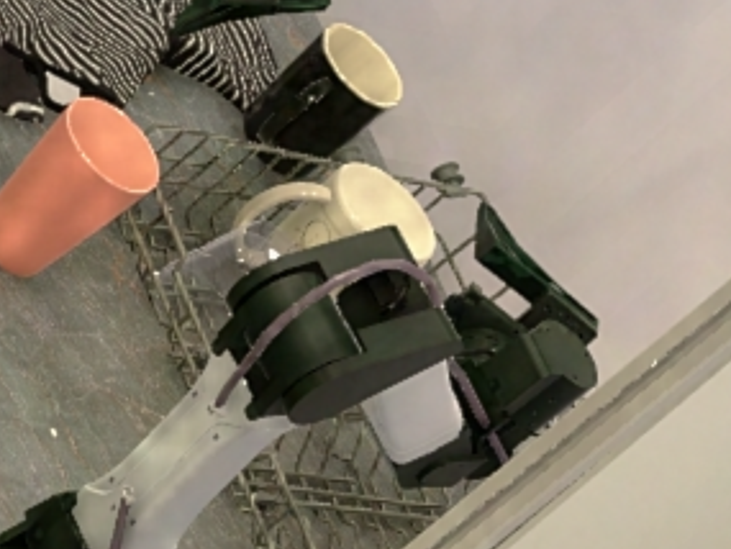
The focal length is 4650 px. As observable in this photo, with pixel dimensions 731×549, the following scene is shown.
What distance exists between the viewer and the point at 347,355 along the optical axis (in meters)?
2.95

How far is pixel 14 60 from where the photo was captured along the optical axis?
367.0cm

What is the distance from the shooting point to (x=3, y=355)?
11.296 ft

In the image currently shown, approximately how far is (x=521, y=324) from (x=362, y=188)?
0.39 meters

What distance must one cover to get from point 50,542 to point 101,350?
431 millimetres

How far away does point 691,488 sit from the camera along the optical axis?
2.56 meters

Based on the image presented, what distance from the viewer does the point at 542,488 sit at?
250.3 cm

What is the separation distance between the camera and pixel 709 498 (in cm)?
258.2

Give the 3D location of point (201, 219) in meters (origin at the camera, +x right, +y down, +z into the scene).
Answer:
(-0.132, -0.044, 3.742)

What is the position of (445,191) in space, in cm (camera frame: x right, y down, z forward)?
(6.6, -6.9, 385.0)

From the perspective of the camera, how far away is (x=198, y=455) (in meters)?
3.02

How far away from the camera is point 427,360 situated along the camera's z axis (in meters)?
2.99

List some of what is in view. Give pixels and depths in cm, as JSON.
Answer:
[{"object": "orange plastic cup", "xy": [50, 214], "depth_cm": 346.2}]

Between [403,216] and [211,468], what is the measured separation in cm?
70.9
